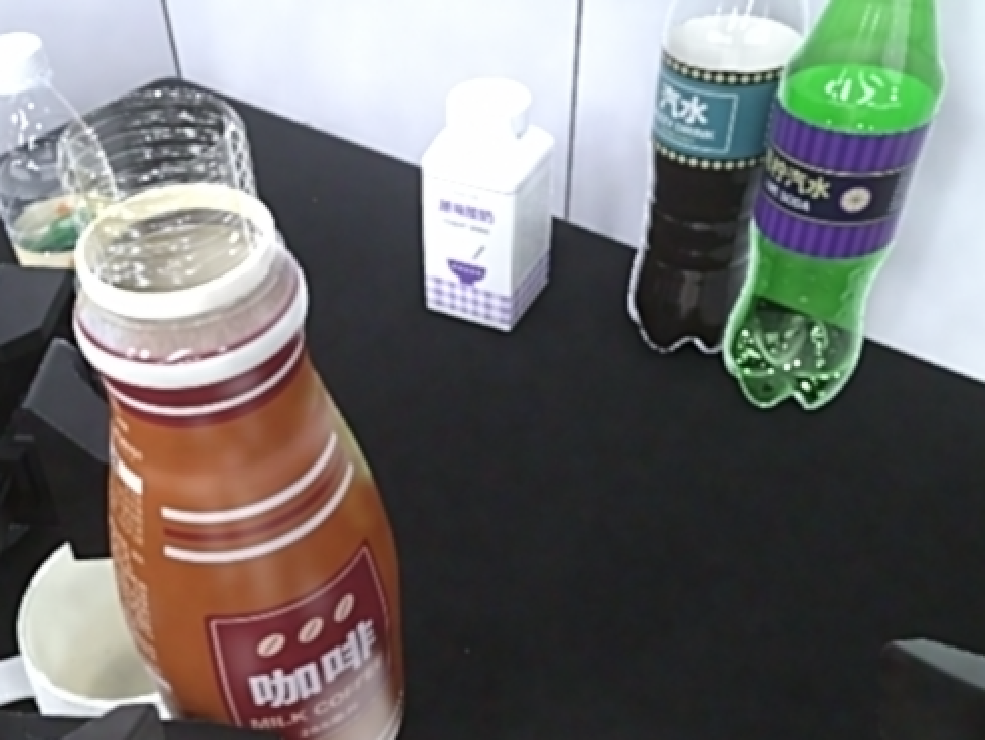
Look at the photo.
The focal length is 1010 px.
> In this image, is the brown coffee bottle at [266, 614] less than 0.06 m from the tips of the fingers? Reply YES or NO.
NO
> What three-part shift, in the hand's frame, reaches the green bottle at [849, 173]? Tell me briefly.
0.182 m right, 0.060 m up and 0.330 m forward, gripper frame.
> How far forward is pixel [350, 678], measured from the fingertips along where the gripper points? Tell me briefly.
That'd be 0.090 m.
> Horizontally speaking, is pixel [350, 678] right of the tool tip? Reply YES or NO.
NO
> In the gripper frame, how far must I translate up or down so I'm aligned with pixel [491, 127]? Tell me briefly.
Around 0.083 m up, I think.
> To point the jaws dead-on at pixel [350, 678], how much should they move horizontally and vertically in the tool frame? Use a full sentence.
It's 0.020 m left and 0.042 m down in the gripper's frame.
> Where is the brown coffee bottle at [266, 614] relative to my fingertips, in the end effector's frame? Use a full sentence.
The gripper should go 0.034 m left, 0.020 m down and 0.073 m forward.
